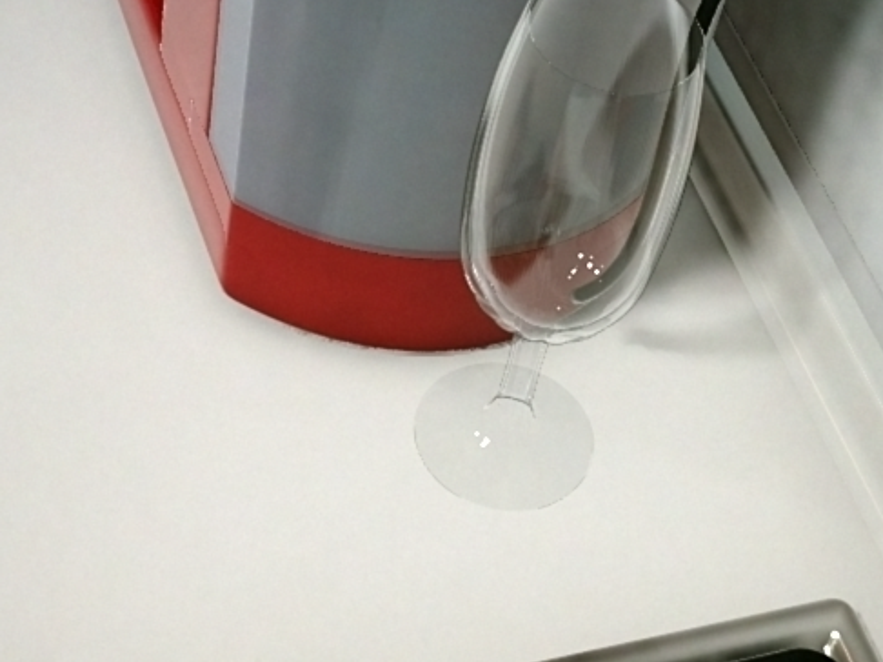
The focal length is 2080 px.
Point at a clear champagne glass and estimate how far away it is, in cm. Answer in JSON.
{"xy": [607, 77], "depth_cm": 67.5}
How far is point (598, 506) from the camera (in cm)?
76.1
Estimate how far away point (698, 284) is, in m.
0.841
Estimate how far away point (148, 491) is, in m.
0.727
